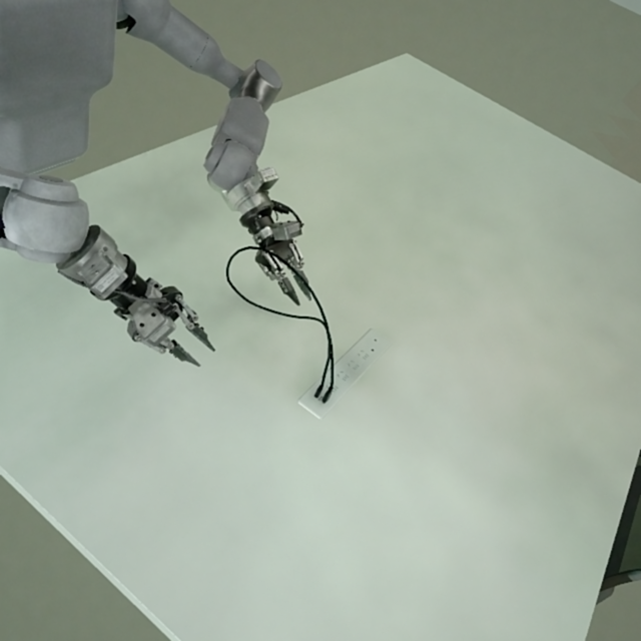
Checking: how far is point column 502, row 187 from my camera right now?
About 205.1 cm

Could you estimate how far point column 345, row 568 is from the camera?
About 97.5 cm

Out of point column 333, row 591 and the black usb cable at column 307, row 317, which one is the farther away?
The black usb cable at column 307, row 317

How far from the camera would you say point column 237, row 441 is?
About 108.3 cm

Camera distance of point column 131, row 428?
About 104.2 cm

depth from camera for point column 296, row 121
About 197.0 cm

